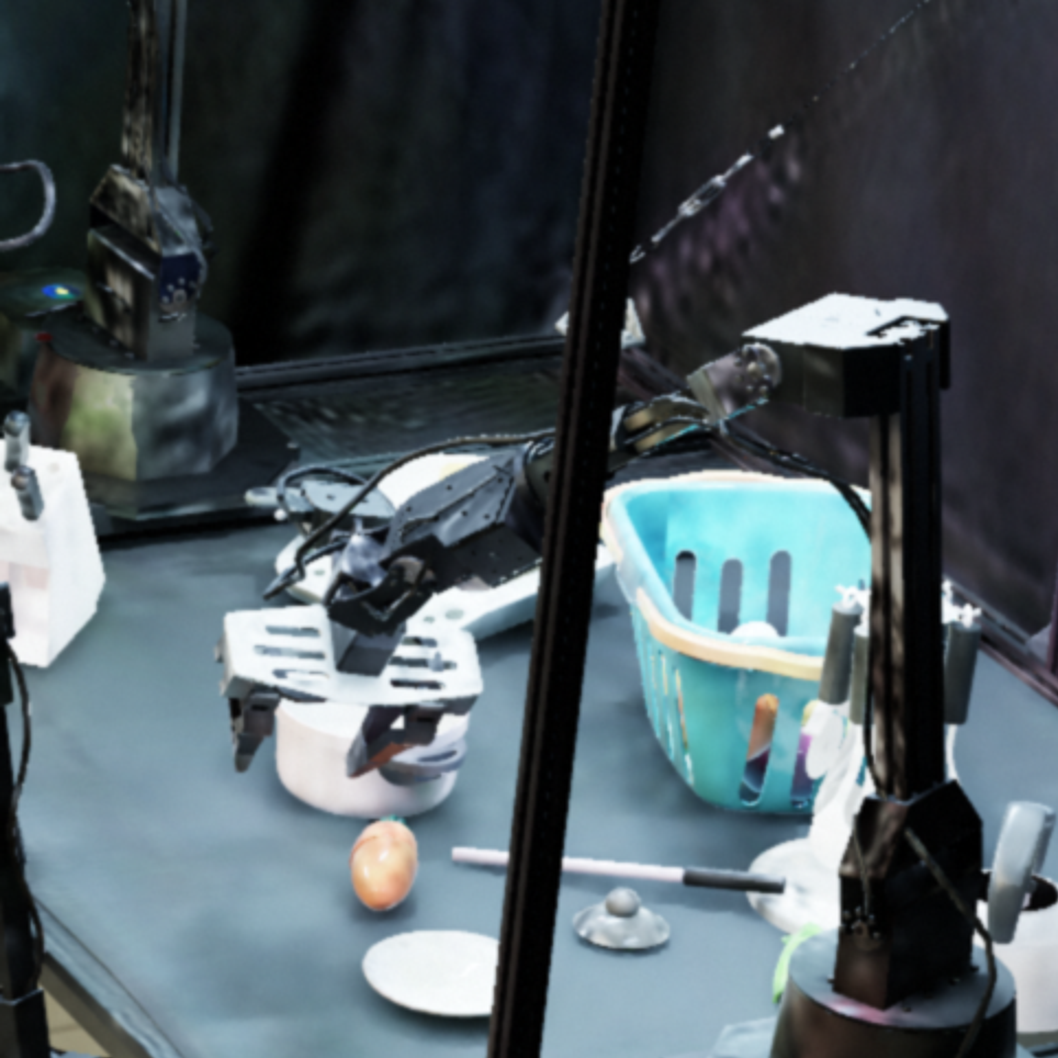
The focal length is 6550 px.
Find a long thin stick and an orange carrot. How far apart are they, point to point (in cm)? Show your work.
Long thin stick: at (740, 879), depth ~ 381.2 cm
Orange carrot: at (376, 868), depth ~ 374.9 cm
Gap across the image ~ 20.8 cm
Depth gap = 381.2 - 374.9 = 6.3 cm
Straight-line distance = sqrt(gap across the image**2 + depth gap**2) = sqrt(20.8**2 + 6.3**2) = 21.7 cm
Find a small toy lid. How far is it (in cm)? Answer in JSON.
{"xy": [620, 916], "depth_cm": 375.8}
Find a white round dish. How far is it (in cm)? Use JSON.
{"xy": [420, 971], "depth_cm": 369.0}
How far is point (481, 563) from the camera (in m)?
3.552
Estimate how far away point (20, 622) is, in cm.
399.6
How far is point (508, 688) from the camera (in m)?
4.064
